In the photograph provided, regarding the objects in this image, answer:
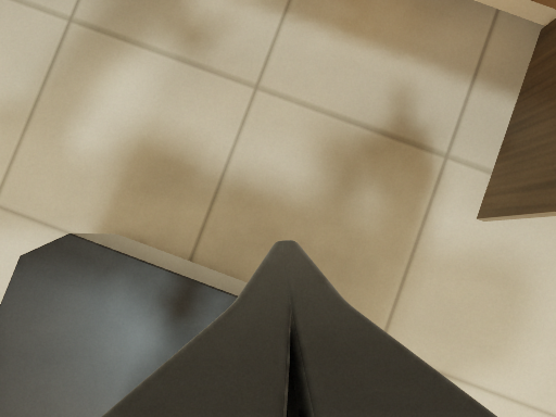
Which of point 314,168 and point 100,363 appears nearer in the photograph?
point 100,363

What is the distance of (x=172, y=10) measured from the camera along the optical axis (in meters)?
0.995

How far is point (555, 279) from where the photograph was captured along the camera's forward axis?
3.131 feet

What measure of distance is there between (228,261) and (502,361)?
627mm

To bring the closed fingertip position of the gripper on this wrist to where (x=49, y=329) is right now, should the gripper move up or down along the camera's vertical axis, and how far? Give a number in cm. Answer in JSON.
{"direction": "down", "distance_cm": 18.0}

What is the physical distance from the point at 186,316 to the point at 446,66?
0.773m

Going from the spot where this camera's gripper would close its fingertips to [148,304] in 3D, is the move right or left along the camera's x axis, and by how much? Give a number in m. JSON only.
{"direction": "left", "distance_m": 0.209}

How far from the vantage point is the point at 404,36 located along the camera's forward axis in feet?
3.249

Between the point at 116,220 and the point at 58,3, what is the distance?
51.4 centimetres

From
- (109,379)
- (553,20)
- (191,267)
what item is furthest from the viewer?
(553,20)

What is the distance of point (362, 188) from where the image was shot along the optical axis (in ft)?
3.176

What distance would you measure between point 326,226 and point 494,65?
0.524m

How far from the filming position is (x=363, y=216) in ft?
3.163

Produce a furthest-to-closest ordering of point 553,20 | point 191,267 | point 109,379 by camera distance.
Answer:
point 553,20 > point 191,267 > point 109,379

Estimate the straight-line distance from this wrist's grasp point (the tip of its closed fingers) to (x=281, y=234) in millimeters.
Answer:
870

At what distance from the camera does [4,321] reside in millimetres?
699

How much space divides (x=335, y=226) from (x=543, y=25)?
65.6 cm

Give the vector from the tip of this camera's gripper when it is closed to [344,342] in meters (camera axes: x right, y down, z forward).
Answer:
(0.005, 0.002, -0.047)

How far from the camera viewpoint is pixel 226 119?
0.979m

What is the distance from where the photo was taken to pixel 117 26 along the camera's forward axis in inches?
39.09

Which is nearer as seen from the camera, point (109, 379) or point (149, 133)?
point (109, 379)

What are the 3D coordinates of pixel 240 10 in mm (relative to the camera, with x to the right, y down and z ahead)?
(-85, -449, 995)

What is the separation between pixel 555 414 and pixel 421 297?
0.373m

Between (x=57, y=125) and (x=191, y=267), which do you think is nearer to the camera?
(x=191, y=267)

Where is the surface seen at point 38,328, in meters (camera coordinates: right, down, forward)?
(-0.381, 0.191, 0.698)

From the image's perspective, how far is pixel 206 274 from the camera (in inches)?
32.18

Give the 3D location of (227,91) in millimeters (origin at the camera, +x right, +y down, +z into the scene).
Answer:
(-113, -261, 983)
